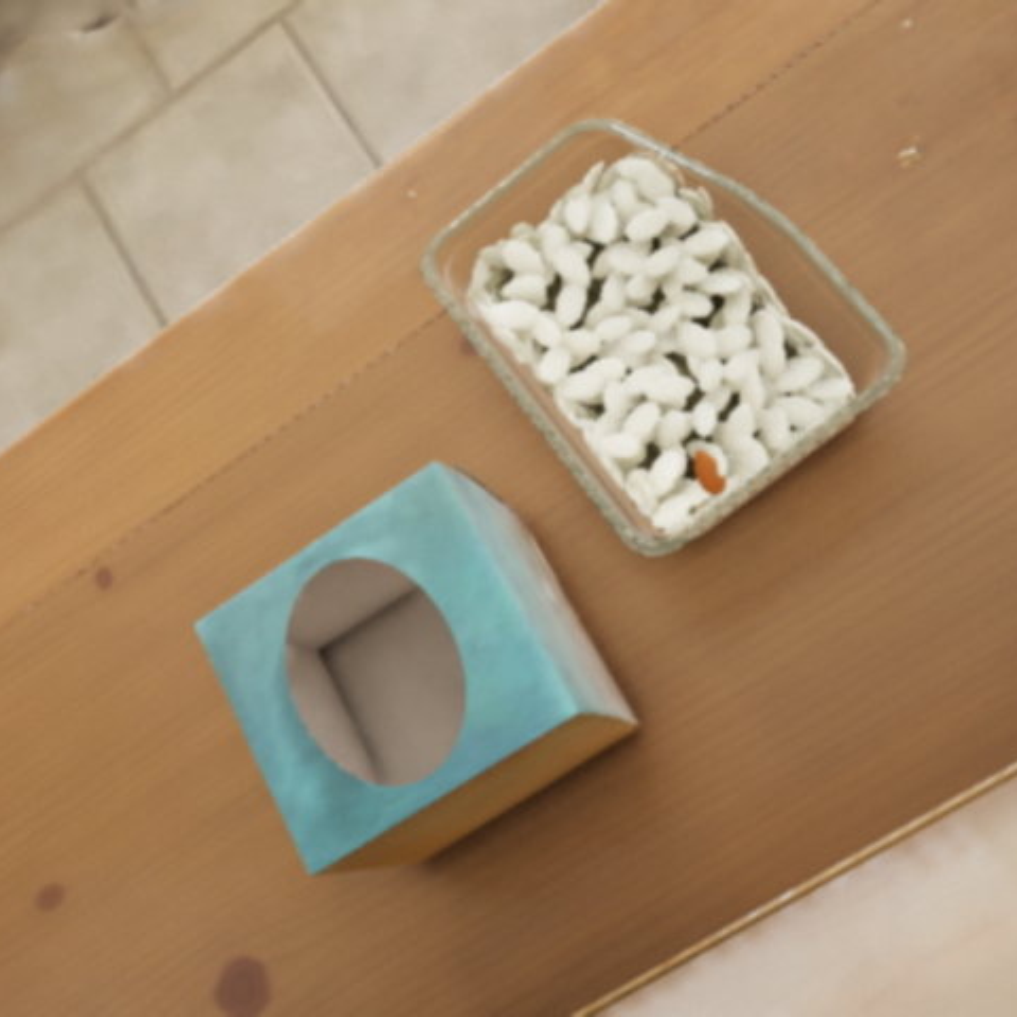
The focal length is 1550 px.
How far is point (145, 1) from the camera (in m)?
1.938
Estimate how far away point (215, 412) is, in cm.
77.3
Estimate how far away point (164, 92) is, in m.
1.898
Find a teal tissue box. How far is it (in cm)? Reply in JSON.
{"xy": [397, 706], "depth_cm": 70.3}
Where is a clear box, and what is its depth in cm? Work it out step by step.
Position in the image: (528, 191)
Endpoints: (527, 414), (783, 218)
Apparent span = √((783 − 527)² + (414 − 218)²) = 322 px
Real span ≈ 12.6 cm
Distance from the camera = focal length × real span / apparent span = 1550 × 12.6 / 322 = 60.7 cm
